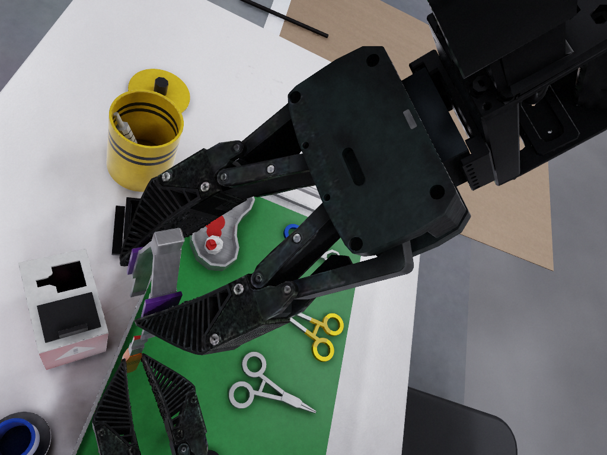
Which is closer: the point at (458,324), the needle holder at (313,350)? needle holder at (313,350)
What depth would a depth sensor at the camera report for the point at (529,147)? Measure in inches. 8.9
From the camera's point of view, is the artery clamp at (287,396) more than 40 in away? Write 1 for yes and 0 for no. 0
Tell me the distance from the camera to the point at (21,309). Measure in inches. 20.2
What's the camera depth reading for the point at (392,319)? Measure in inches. 27.1
